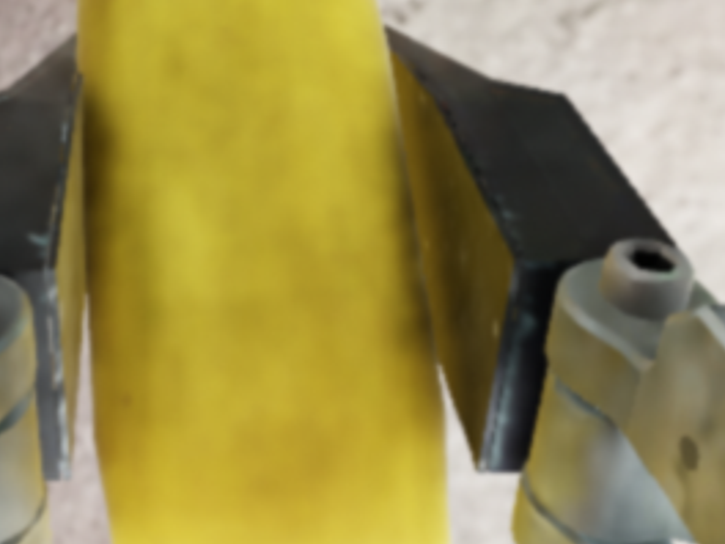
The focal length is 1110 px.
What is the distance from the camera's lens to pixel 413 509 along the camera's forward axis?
0.091 meters

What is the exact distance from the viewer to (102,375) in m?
0.094

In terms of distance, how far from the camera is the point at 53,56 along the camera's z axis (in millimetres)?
113

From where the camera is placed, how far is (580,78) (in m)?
0.320

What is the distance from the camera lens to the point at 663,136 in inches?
12.33

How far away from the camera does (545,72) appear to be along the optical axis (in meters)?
0.323

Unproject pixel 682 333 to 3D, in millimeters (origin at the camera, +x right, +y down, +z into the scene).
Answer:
(17, 3, 67)

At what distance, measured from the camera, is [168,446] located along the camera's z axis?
0.089 metres

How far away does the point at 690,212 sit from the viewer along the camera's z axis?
1.017 feet

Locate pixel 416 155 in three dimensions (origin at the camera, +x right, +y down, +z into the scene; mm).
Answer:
(5, -11, 109)

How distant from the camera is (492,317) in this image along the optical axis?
8.8cm
